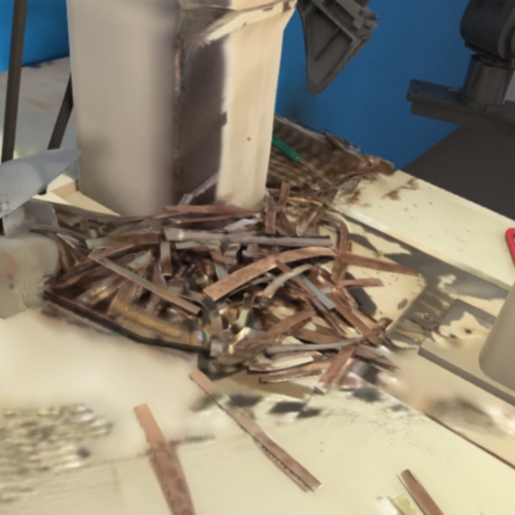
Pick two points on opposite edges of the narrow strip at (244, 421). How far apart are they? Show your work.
True span ~ 10.8 cm
Opposite edges: (191, 372), (317, 487)
Span in the image = sqrt((317 - 191)**2 + (487 - 372)**2) = 171 px
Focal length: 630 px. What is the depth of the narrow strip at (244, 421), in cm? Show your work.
Distance = focal length * true span / span in the image = 630 * 10.8 / 171 = 39.8 cm
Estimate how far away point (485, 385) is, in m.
0.442
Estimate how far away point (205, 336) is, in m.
0.427
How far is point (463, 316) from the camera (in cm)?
49.6
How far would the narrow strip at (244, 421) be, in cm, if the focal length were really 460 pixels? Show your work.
Distance = focal length * true span / span in the image = 460 * 10.8 / 171 = 29.1 cm
